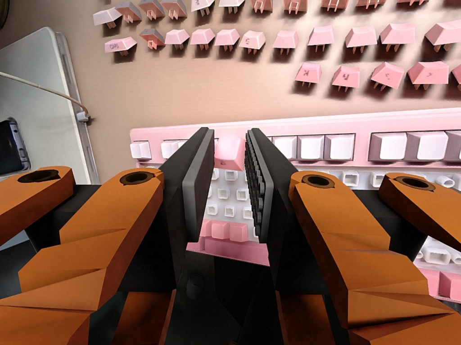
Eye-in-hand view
Input: Looking down the gripper's axis, how far ahead of the tips is the pink keycap at column 427, row 69?
Output: Approximately 1.5in.
Input: From the camera, how far is the white charging cable?
Output: Approximately 9.9in.
Input: To center the pink keycap at column 427, row 69 on the gripper's axis, what sideways and vertical motion is required?
Output: 5.0in right and 1.6in up.
Input: What lateral correction lines the TCP up with the white charging cable?
Output: 7.4in left.
